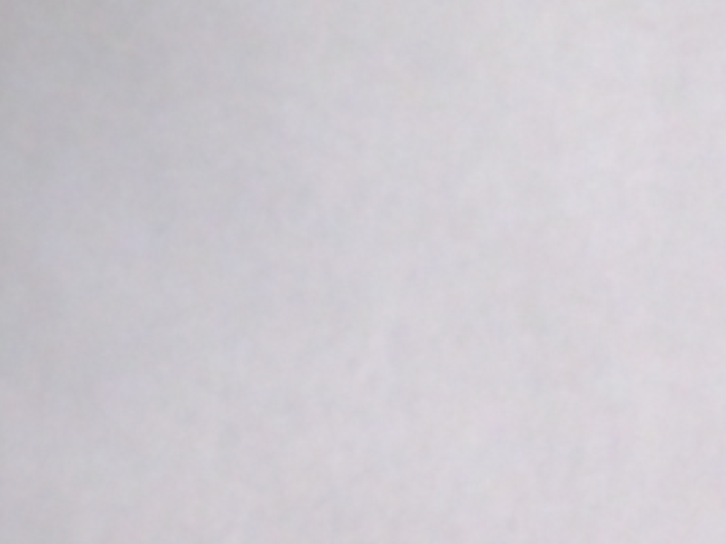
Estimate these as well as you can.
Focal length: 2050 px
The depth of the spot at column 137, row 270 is 21.6 centimeters.
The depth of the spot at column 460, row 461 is 26.3 centimeters.
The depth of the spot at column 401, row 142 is 24.6 centimeters.
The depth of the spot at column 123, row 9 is 21.0 centimeters.
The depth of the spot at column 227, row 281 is 22.7 centimeters.
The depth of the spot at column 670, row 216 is 29.3 centimeters.
